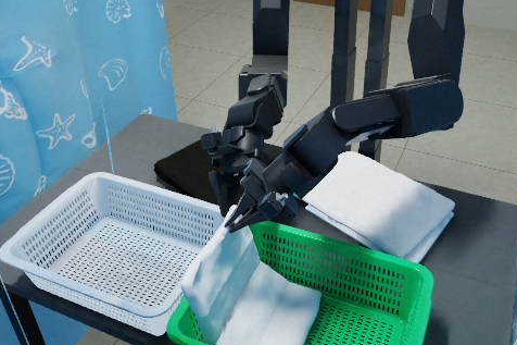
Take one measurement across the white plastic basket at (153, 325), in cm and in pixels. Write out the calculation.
True span ≈ 25.1 cm
Opposite edges: (83, 305), (133, 180)
Apparent span = √((133 - 83)² + (305 - 180)²) = 135 px
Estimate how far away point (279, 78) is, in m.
1.151
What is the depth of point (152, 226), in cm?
108.6
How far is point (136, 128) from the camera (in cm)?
143.5
